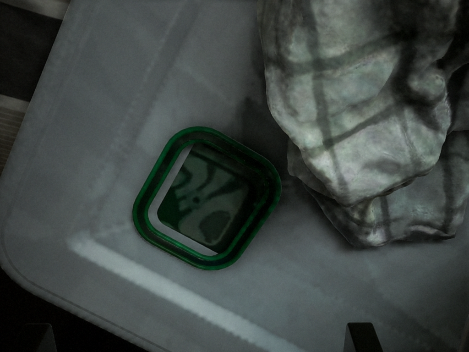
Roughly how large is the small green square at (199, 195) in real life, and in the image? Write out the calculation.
Real span ~ 7.8 cm
Edges: (152, 168), (259, 230)
Span in pixels = sqrt((259 - 152)**2 + (230 - 168)**2) = 124 px
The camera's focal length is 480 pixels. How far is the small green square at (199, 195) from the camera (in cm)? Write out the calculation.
Depth = focal length * real span / span in pixels = 480 * 7.8 / 124 = 30.2 cm
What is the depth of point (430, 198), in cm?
28.9
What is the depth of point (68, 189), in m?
0.30
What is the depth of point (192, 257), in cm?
31.9
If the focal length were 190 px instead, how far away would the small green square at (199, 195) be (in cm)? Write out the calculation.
Depth = focal length * real span / span in pixels = 190 * 7.8 / 124 = 12.0 cm
